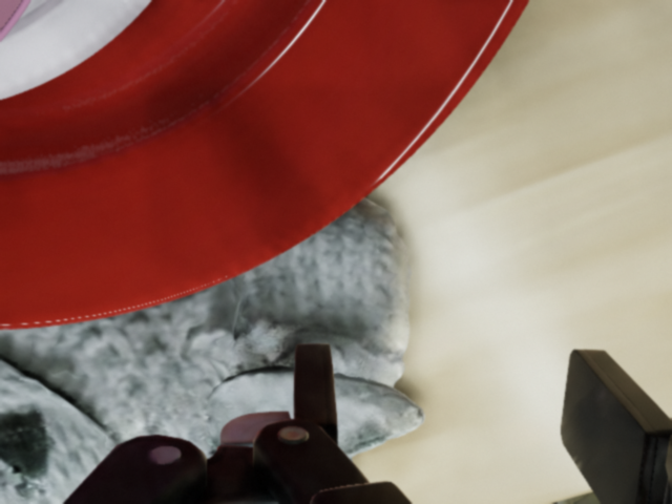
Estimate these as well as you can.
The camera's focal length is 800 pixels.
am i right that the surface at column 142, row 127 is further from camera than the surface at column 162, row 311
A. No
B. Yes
A. No
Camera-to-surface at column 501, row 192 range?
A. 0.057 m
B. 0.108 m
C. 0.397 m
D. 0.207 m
D. 0.207 m
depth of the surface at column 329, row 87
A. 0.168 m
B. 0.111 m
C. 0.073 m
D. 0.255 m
A. 0.168 m
